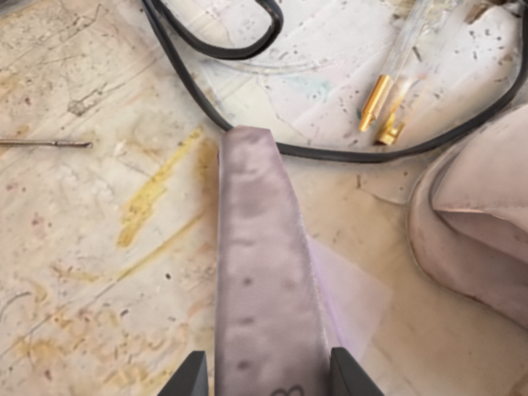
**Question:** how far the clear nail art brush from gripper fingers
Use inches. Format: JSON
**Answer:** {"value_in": 6.5}

